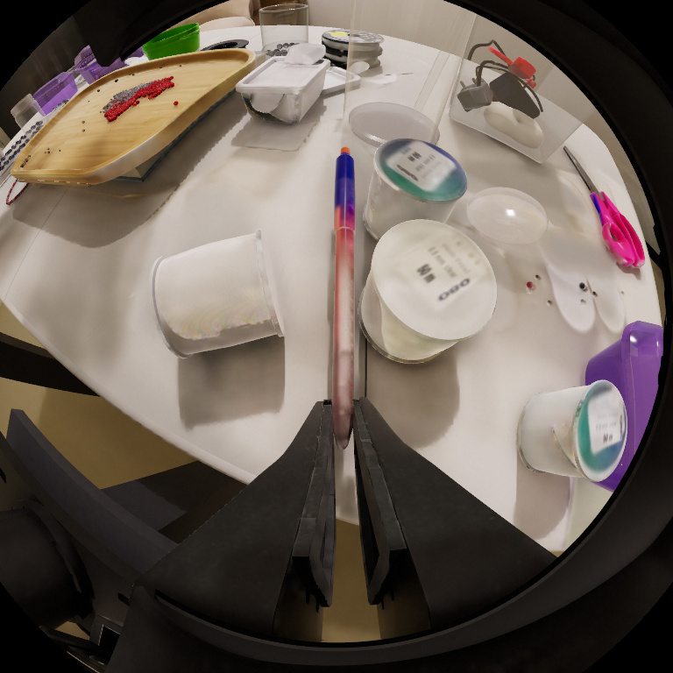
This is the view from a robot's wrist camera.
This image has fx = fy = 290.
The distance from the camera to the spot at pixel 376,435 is 7 cm.
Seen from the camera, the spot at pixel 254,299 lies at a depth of 10 cm.
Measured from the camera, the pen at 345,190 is 12 cm away.
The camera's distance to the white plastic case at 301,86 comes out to 15 cm.
